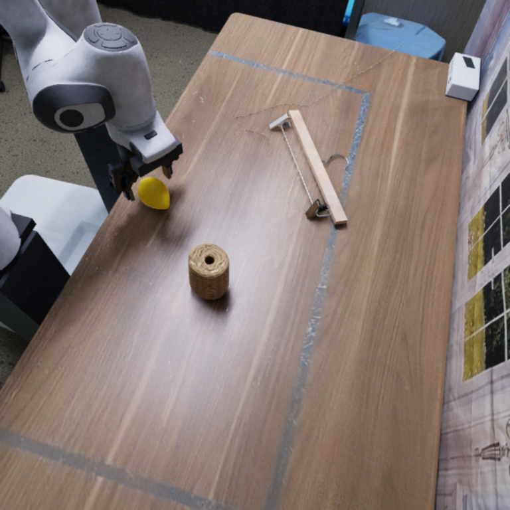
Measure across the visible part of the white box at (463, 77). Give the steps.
Actual size ≈ 8.7 cm
Opposite edges: (447, 75), (480, 79)
Size in pixels = sqrt((480 - 447)^2 + (79 - 75)^2) = 33 px
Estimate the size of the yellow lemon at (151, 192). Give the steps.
Actual size ≈ 6.4 cm
Opposite edges: (137, 192), (168, 192)
Size in pixels = 168 - 137 = 31 px
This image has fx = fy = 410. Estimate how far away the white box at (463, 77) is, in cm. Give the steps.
Distance from the camera = focal length * actual size / size in pixels = 410 * 8.7 / 33 = 108.1 cm
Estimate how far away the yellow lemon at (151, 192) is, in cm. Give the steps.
Distance from the camera = focal length * actual size / size in pixels = 410 * 6.4 / 31 = 84.6 cm
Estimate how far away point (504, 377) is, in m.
0.58
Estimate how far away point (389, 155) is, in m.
1.01
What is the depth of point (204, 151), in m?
0.98
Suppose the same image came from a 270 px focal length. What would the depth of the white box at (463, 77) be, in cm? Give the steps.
Distance from the camera = focal length * actual size / size in pixels = 270 * 8.7 / 33 = 71.2 cm
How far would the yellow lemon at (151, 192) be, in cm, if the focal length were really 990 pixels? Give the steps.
Distance from the camera = focal length * actual size / size in pixels = 990 * 6.4 / 31 = 204.4 cm
